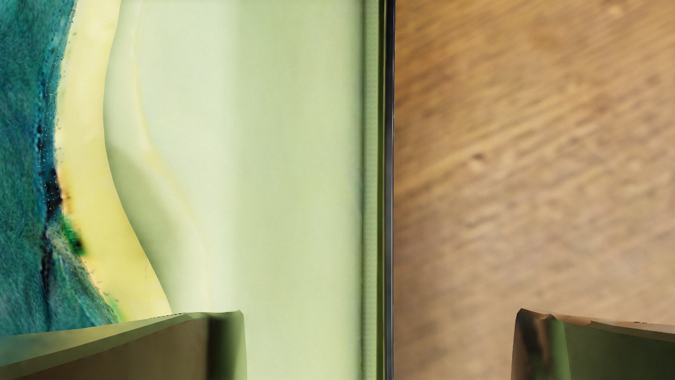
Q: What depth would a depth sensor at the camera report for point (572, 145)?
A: Somewhere near 17.4 cm.
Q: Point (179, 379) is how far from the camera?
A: 6.5 cm from the camera.
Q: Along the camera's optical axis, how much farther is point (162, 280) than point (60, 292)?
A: 2.4 cm more distance.
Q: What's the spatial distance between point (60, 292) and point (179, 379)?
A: I'd say 10.2 cm.
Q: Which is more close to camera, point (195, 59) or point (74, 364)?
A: Point (74, 364) is the nearer one.
